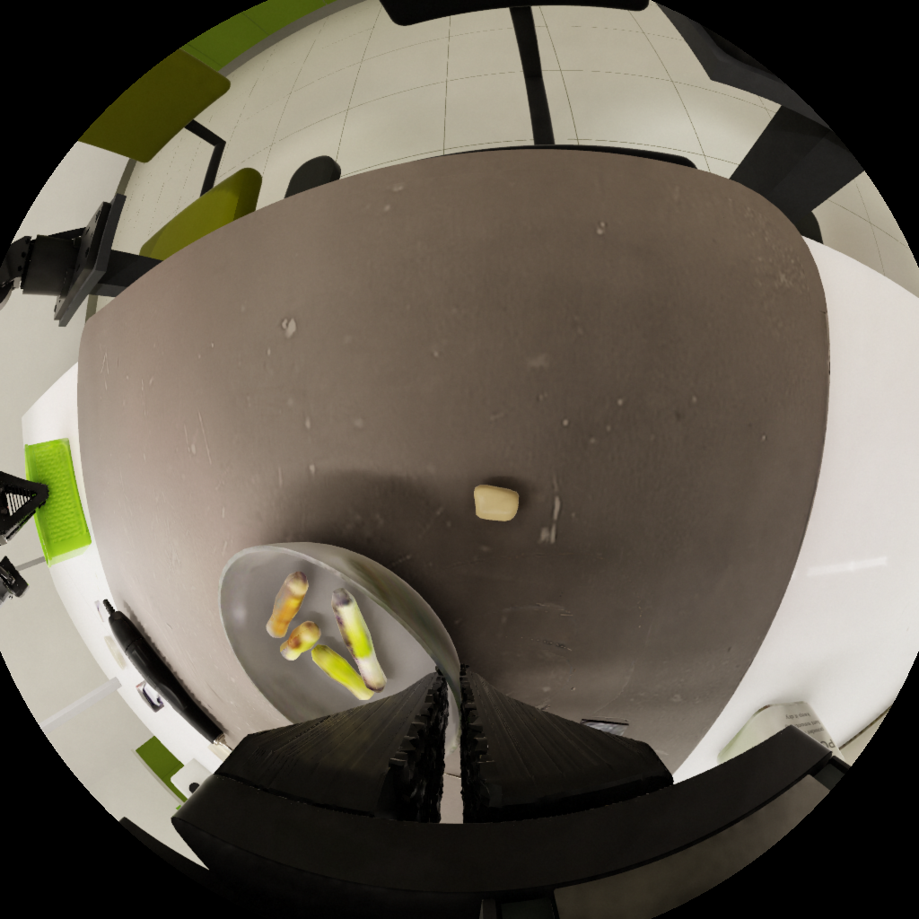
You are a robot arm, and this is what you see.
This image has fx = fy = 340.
How far is the green plastic basket seen at (78, 533) displaced sideways from the gripper fingers? Give it in centimetres. Round it. Use signs: + is right.
Answer:
-43
How far forward, along the gripper's axis, is the green plastic basket seen at (78, 533) from the tips of the jaws? Give it in centimetres. Round it.
Answer:
12
Along the gripper's pointing direction, how far is the fingertip plane from the black rotary handpiece seen at (158, 678)? Give it in centimetres. Round it.
Answer:
9
For the black rotary handpiece seen at (158, 678), give the up-or-down offset from the gripper's boresight in the wrist image. Give it in centimetres. Round it. Count down as positive.
Answer:
+12
Gripper needs to go left or right to reach the black rotary handpiece seen at (158, 678)?
Answer:
left
